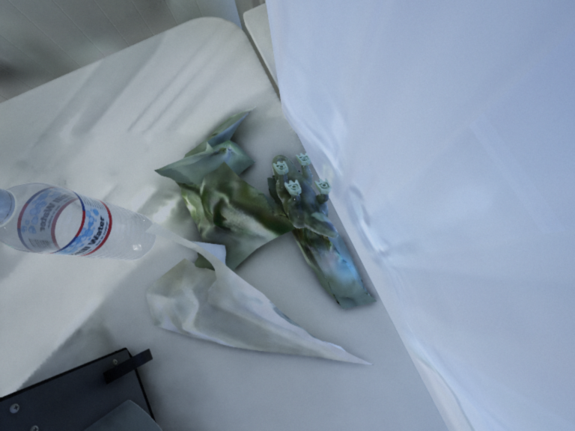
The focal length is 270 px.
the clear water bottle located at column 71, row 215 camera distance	0.240 meters
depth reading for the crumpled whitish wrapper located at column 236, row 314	0.299 meters
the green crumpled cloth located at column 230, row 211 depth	0.328 meters
